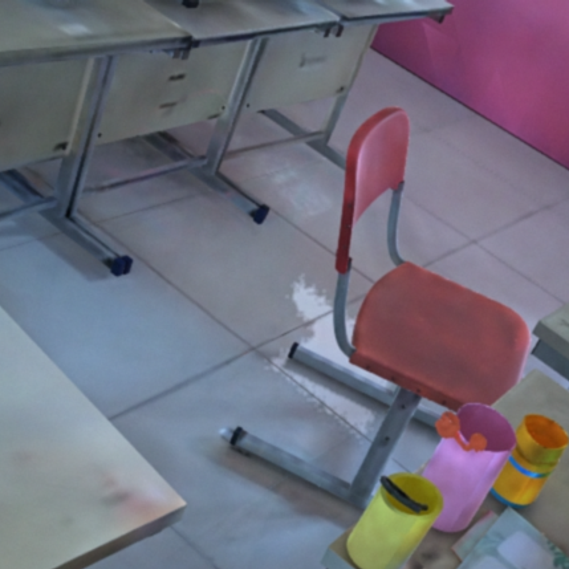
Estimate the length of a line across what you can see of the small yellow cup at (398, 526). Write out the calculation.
True size ≈ 6.8 cm
Edges: (366, 509), (421, 538)
Size in pixels = √((421 - 366)² + (538 - 509)²) = 62 px
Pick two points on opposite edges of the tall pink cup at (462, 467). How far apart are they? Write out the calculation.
True size ≈ 7.6 cm
Edges: (435, 451), (492, 485)
Size in pixels = √((492 - 435)² + (485 - 451)²) = 66 px
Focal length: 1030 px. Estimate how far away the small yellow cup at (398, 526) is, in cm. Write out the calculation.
Depth = focal length · true size / size in pixels = 1030 · 6.8 / 62 = 113.0 cm
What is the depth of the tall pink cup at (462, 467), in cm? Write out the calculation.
Depth = focal length · true size / size in pixels = 1030 · 7.6 / 66 = 118.6 cm
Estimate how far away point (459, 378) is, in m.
2.084
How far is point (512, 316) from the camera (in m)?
2.360
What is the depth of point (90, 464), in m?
1.135
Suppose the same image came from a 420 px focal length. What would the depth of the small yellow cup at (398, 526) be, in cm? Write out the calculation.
Depth = focal length · true size / size in pixels = 420 · 6.8 / 62 = 46.1 cm
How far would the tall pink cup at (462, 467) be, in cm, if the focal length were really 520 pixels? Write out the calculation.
Depth = focal length · true size / size in pixels = 520 · 7.6 / 66 = 59.9 cm
